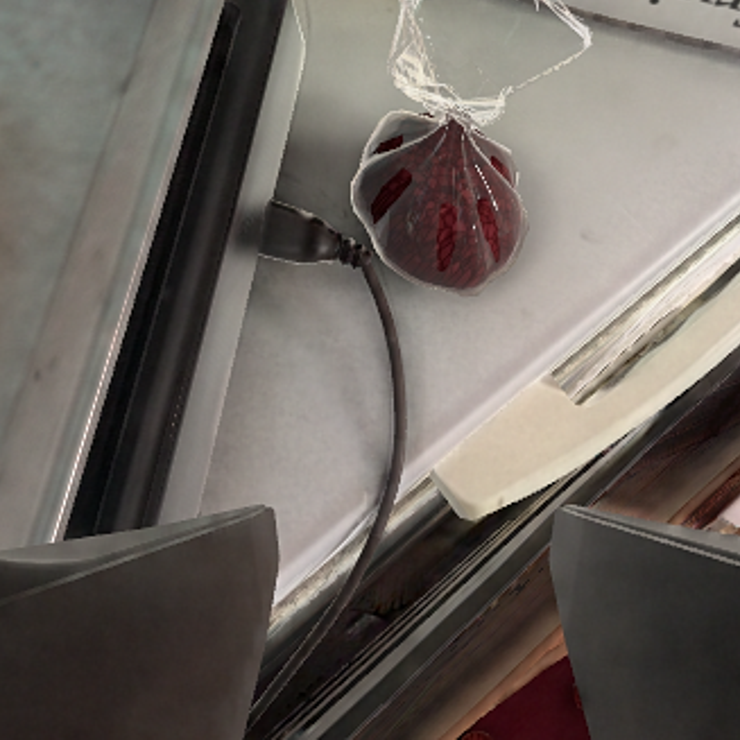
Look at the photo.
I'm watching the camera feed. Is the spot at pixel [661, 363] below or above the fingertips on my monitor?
above

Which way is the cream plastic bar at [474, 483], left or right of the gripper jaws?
right

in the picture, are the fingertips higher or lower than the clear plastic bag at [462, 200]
lower

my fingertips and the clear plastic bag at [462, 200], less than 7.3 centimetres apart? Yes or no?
no

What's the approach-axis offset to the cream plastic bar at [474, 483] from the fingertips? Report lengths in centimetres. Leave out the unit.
14.8

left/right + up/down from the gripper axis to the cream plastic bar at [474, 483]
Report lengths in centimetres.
2.7 to the right and 13.4 down

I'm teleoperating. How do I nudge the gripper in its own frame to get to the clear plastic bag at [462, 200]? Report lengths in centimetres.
2.0 to the right, 2.4 down and 17.8 forward

